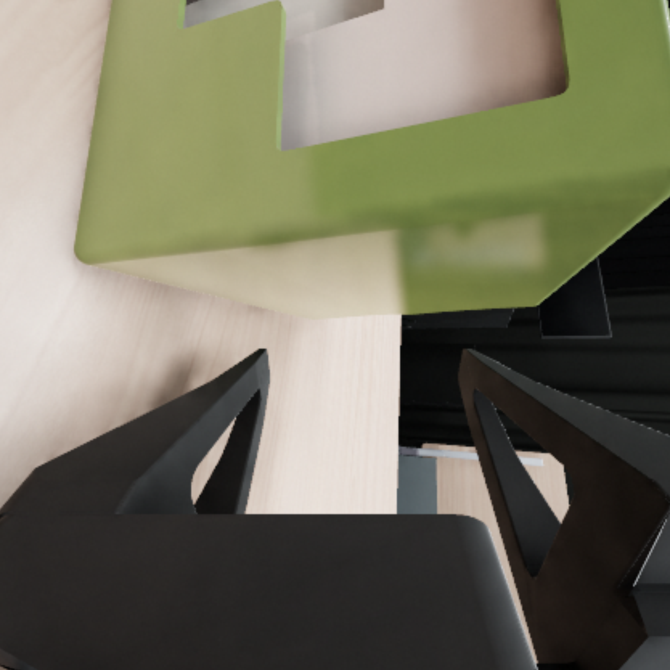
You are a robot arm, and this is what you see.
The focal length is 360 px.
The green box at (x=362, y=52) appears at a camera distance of 2.7 in.
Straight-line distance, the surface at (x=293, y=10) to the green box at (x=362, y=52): 1.3 in.
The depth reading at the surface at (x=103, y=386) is 4.0 in.
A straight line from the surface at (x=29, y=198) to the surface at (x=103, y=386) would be 2.0 in long.
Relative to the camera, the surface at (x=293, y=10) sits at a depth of 3.3 in.
